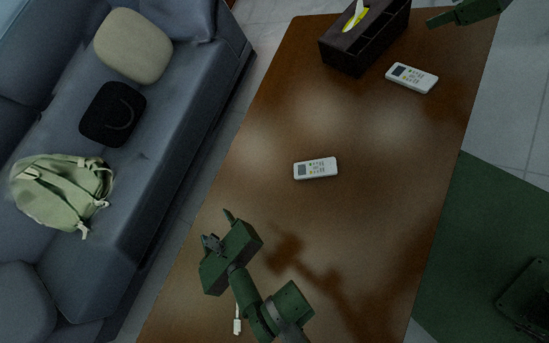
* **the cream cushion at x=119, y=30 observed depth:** 1162 millimeters
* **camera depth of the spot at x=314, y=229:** 618 millimeters
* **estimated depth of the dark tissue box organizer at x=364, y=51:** 642 millimeters
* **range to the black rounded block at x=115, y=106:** 1144 millimeters
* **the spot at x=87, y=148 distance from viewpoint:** 1289 millimeters
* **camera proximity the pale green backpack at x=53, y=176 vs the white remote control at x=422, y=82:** the white remote control
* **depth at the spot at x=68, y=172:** 1107 millimeters
